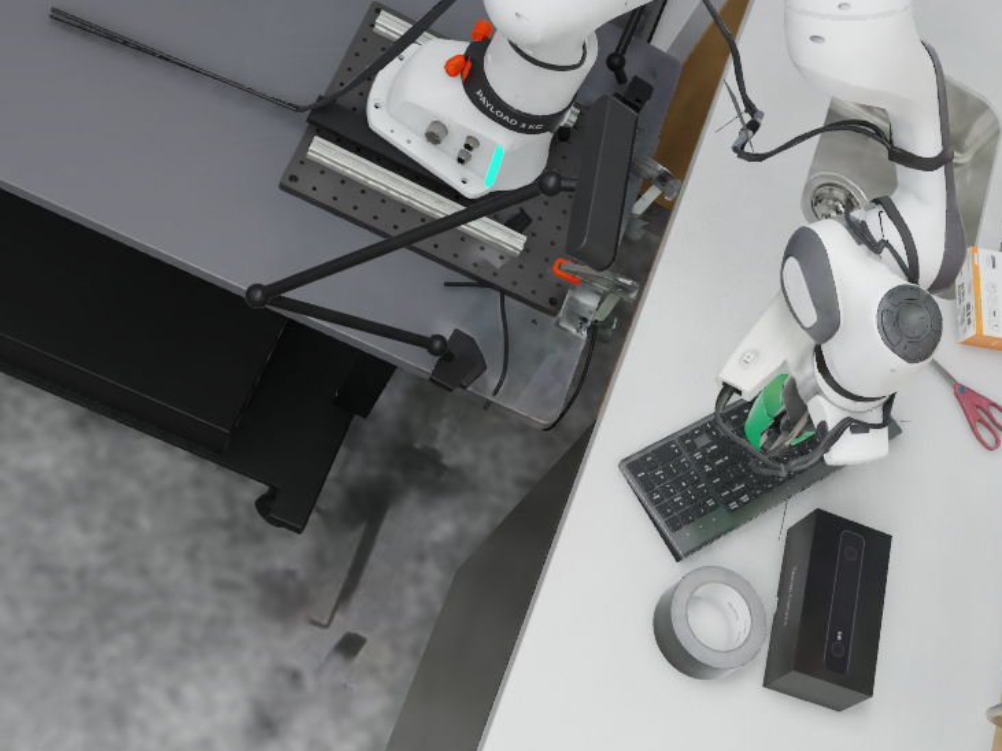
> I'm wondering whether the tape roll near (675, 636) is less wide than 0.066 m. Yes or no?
no
